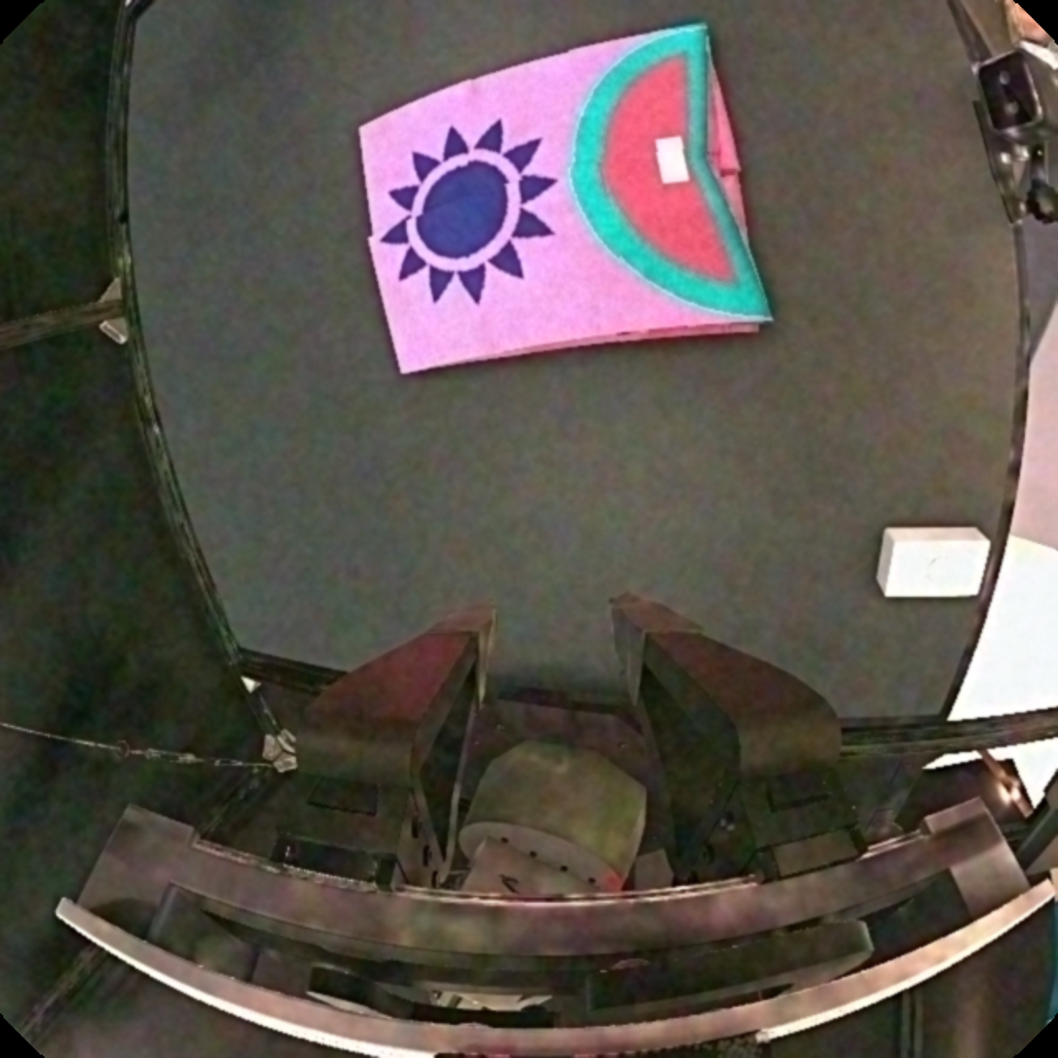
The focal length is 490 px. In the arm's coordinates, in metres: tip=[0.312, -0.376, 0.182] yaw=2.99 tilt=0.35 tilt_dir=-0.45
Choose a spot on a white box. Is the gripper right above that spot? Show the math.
White box: pixel (928, 559)
Going straight down, the gripper lands at: (629, 461)
Offset right in the image ~ 0.186 m
Offset up in the image ~ -0.025 m
Image right, in the arm's axes = (cos(yaw), sin(yaw)) = (cos(2.99), sin(2.99)) = (-0.989, 0.151)
Image up, in the arm's axes = (-sin(yaw), cos(yaw)) = (-0.151, -0.989)
Move = offset right * image right + offset up * image up = 0.186 * (-0.989, 0.151) + (-0.025) * (-0.151, -0.989) = (-0.180, 0.053) m
New position = tip + move = (0.312, -0.376) + (-0.180, 0.053) = (0.132, -0.323) m
Distance to move = sqrt((-0.180)**2 + 0.053**2) = 0.188 m
Lined up (within 0.02 m)? 0.188 >= 0.02, so no
